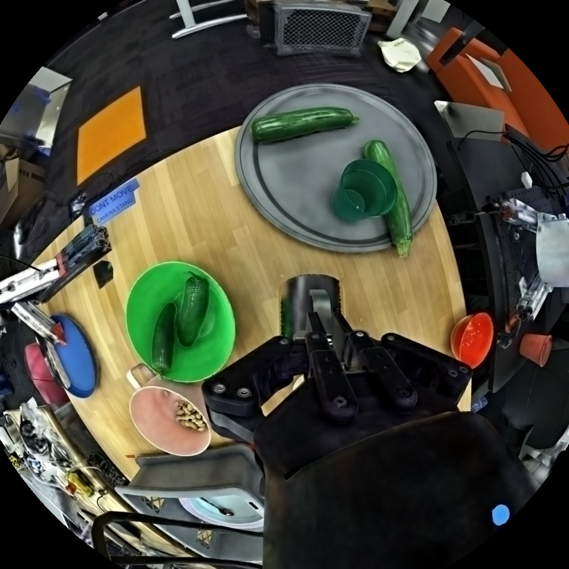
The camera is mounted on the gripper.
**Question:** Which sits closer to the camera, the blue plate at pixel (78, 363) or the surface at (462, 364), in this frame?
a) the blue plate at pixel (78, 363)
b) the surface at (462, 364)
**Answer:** b)

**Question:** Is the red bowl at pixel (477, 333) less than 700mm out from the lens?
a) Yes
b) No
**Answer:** a)

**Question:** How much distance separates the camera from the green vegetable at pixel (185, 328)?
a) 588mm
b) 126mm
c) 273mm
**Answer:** c)

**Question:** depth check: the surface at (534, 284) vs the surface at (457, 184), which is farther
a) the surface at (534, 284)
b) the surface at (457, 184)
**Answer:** b)

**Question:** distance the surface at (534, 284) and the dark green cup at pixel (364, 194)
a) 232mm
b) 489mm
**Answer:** b)

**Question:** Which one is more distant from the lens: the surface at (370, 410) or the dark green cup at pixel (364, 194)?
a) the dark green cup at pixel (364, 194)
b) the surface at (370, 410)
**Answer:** a)

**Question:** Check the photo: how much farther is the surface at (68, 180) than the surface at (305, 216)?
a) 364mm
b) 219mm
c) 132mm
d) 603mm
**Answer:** d)

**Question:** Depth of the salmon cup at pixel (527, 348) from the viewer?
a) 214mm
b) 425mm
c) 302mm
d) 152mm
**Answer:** c)

